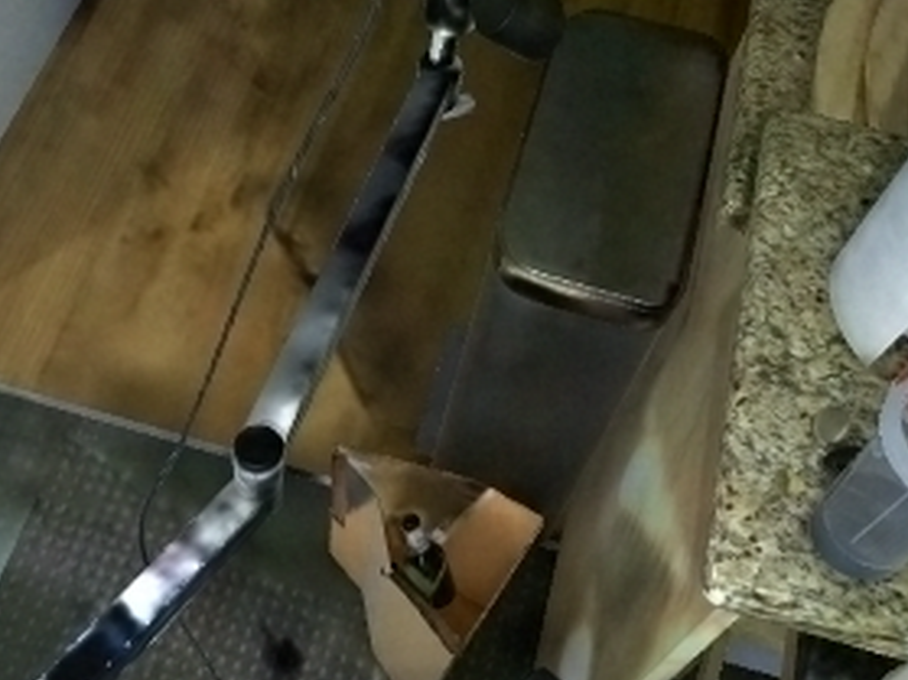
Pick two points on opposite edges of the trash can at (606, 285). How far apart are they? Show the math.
Physical span ~ 22.2 cm
Edges: (491, 244), (676, 310)
Apparent span = sqrt((676 - 491)**2 + (310 - 244)**2) = 196 px
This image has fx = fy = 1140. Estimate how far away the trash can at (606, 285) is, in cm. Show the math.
Depth = focal length * physical span / apparent span = 1140 * 22.2 / 196 = 129.1 cm
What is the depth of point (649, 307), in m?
1.29
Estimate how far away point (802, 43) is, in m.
1.25
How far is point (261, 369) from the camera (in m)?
2.01
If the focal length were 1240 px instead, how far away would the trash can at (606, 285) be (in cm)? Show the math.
Depth = focal length * physical span / apparent span = 1240 * 22.2 / 196 = 140.4 cm
